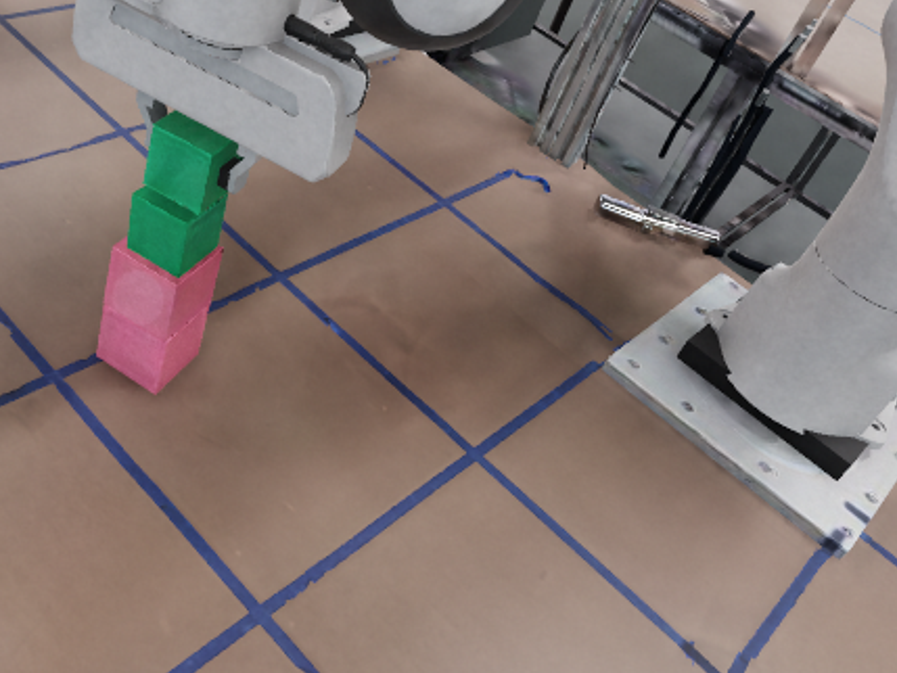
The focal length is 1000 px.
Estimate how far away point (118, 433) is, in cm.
74.1
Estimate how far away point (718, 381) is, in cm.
93.2
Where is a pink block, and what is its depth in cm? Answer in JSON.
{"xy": [153, 295], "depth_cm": 72.1}
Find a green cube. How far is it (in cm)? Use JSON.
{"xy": [195, 237], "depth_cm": 70.1}
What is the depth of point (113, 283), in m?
0.74
